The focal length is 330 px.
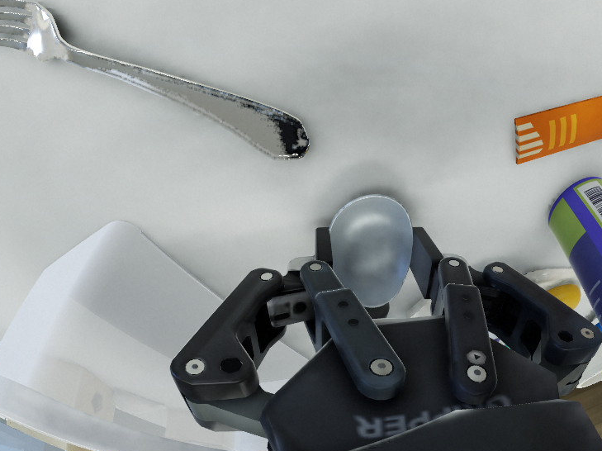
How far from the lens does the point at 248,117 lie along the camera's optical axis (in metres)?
0.130

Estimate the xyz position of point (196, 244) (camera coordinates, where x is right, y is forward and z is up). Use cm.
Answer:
(-6.3, 19.2, -1.2)

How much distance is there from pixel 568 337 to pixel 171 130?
0.573 feet

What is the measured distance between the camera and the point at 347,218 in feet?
0.537

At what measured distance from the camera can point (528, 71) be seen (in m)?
0.106

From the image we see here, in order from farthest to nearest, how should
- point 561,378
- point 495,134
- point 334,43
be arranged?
point 495,134, point 334,43, point 561,378

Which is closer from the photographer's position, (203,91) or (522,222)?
(203,91)

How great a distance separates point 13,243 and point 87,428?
20.2 cm

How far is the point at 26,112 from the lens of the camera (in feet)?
0.408

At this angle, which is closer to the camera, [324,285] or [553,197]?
[324,285]

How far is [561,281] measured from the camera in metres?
0.220

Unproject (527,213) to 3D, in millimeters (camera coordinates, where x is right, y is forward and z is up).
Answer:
(136, 166, 7)

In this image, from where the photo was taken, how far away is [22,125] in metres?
0.129

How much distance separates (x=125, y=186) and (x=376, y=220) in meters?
0.136

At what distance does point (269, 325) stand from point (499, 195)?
0.137 meters

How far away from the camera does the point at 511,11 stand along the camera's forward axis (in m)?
0.089

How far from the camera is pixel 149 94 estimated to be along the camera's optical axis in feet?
0.406

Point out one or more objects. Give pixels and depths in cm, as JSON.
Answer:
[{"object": "silver utensil", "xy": [244, 116], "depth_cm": 13.0}]
